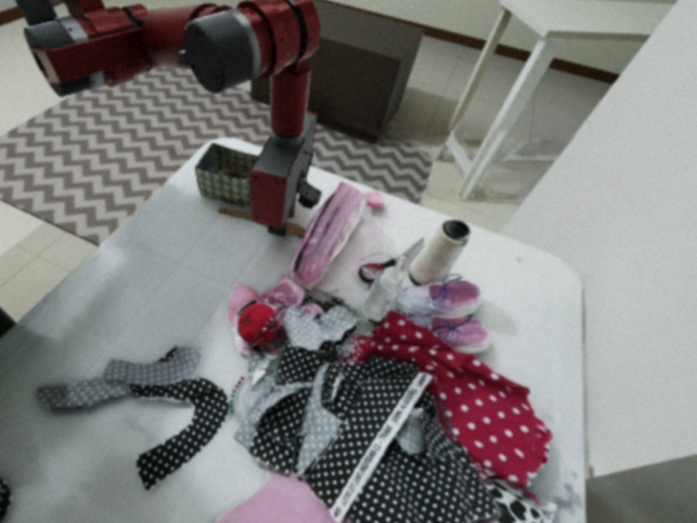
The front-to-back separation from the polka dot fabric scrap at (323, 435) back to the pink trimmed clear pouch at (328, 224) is 12 cm.
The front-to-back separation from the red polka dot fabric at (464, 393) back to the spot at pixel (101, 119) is 130 cm.
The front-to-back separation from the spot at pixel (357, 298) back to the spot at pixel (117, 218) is 85 cm.
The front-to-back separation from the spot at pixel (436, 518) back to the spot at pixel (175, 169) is 128 cm.
